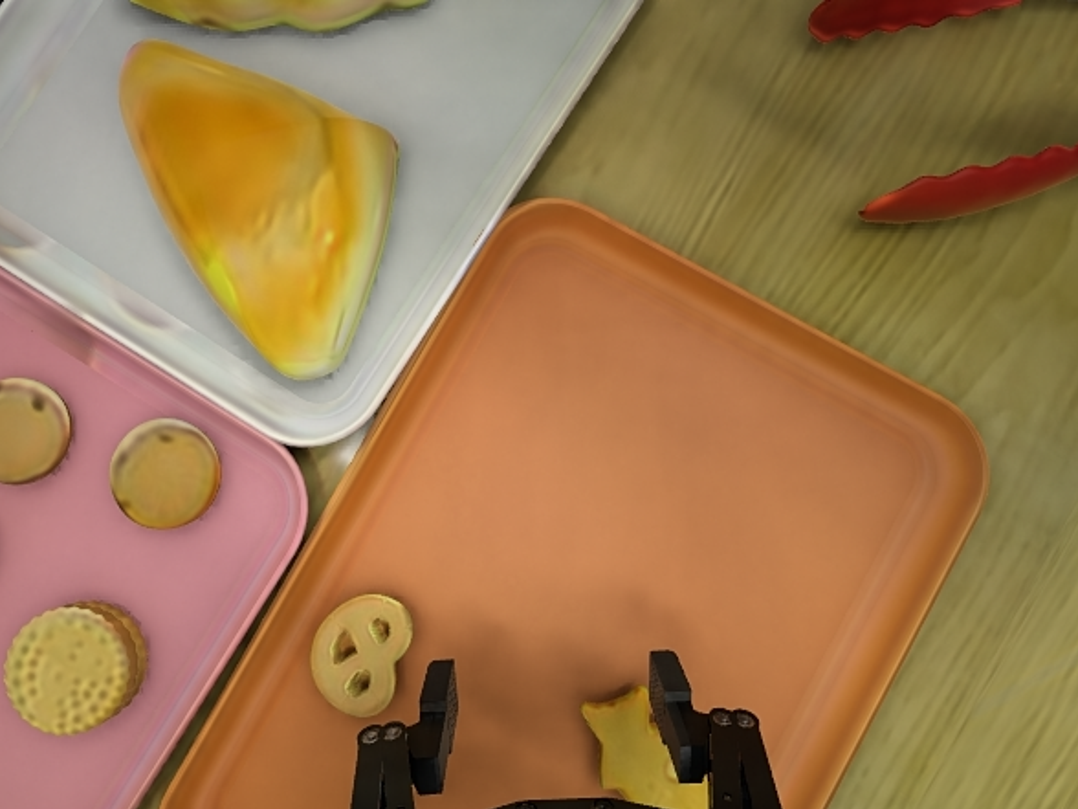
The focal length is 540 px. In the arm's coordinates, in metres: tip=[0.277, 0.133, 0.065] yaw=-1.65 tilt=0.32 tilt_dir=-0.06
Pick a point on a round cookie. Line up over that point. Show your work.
Round cookie: at (154, 472)
Going straight down, the gripper lands at: (548, 635)
Error right in the image ~ -0.151 m
Error up in the image ~ 0.071 m
Image right, in the arm's axes = (cos(yaw), sin(yaw)) = (cos(-1.65), sin(-1.65)) = (-0.079, -0.997)
Image up, in the arm's axes = (-sin(yaw), cos(yaw)) = (0.997, -0.079)
Move = error right * image right + error up * image up = -0.151 * (-0.079, -0.997) + 0.071 * (0.997, -0.079) = (0.083, 0.145) m
New position = tip + move = (0.277, 0.133) + (0.083, 0.145) = (0.360, 0.278) m
Distance to move = sqrt(0.083**2 + 0.145**2) = 0.167 m
Lined up already (within 0.02 m)? 0.167 >= 0.02, so no
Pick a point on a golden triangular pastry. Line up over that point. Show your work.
Golden triangular pastry: at (275, 164)
Going straight down, the gripper lands at: (548, 635)
Error right in the image ~ -0.086 m
Error up in the image ~ 0.175 m
Image right, in the arm's axes = (cos(yaw), sin(yaw)) = (cos(-1.65), sin(-1.65)) = (-0.079, -0.997)
Image up, in the arm's axes = (-sin(yaw), cos(yaw)) = (0.997, -0.079)
Move = error right * image right + error up * image up = -0.086 * (-0.079, -0.997) + 0.175 * (0.997, -0.079) = (0.181, 0.072) m
New position = tip + move = (0.277, 0.133) + (0.181, 0.072) = (0.458, 0.205) m
Distance to move = sqrt(0.181**2 + 0.072**2) = 0.195 m
Lined up already (within 0.02 m)? 0.195 >= 0.02, so no
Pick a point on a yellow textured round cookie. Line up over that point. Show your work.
Yellow textured round cookie: at (48, 676)
Going straight down, the gripper lands at: (548, 635)
Error right in the image ~ -0.188 m
Error up in the image ~ -0.003 m
Image right, in the arm's axes = (cos(yaw), sin(yaw)) = (cos(-1.65), sin(-1.65)) = (-0.079, -0.997)
Image up, in the arm's axes = (-sin(yaw), cos(yaw)) = (0.997, -0.079)
Move = error right * image right + error up * image up = -0.188 * (-0.079, -0.997) + (-0.003) * (0.997, -0.079) = (0.012, 0.188) m
New position = tip + move = (0.277, 0.133) + (0.012, 0.188) = (0.289, 0.321) m
Distance to move = sqrt(0.012**2 + 0.188**2) = 0.188 m
Lined up already (within 0.02 m)? 0.188 >= 0.02, so no
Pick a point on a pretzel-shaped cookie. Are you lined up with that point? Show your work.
Pretzel-shaped cookie: at (365, 666)
Going straight down, the gripper lands at: (548, 635)
Error right in the image ~ -0.071 m
Error up in the image ~ -0.007 m
Image right, in the arm's axes = (cos(yaw), sin(yaw)) = (cos(-1.65), sin(-1.65)) = (-0.079, -0.997)
Image up, in the arm's axes = (-sin(yaw), cos(yaw)) = (0.997, -0.079)
Move = error right * image right + error up * image up = -0.071 * (-0.079, -0.997) + (-0.007) * (0.997, -0.079) = (-0.001, 0.071) m
New position = tip + move = (0.277, 0.133) + (-0.001, 0.071) = (0.276, 0.204) m
Distance to move = sqrt((-0.001)**2 + 0.071**2) = 0.071 m
Lined up (within 0.02 m)? 0.071 >= 0.02, so no
